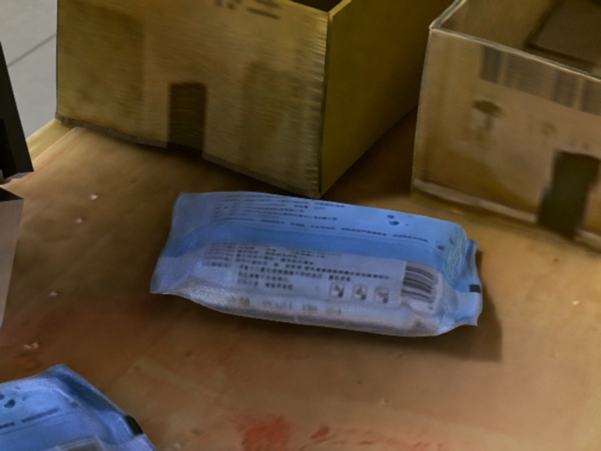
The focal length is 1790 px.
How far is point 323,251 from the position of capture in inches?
26.79

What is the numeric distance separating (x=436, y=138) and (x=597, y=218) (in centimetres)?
7.4

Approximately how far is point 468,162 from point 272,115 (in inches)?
3.27

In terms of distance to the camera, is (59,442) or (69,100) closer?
(59,442)

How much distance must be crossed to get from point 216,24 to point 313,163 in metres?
0.070

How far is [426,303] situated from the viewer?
0.662 meters

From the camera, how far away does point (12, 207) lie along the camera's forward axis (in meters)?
0.456

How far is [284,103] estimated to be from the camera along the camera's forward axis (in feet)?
2.416

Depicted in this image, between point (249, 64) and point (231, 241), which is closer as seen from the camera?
point (231, 241)

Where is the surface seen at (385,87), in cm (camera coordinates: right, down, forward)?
(3.7, -6.0, 78.5)

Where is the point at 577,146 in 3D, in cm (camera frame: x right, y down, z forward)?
(11.1, -3.2, 71.4)

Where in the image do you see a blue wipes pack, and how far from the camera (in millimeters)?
(380,287), 665 millimeters

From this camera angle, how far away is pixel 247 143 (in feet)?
2.471

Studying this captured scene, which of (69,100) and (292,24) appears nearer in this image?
(292,24)

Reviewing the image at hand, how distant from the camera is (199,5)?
73.4 centimetres

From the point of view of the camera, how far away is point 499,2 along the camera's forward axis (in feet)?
2.654

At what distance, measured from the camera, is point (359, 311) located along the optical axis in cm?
66.6

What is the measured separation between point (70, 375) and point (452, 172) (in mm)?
205
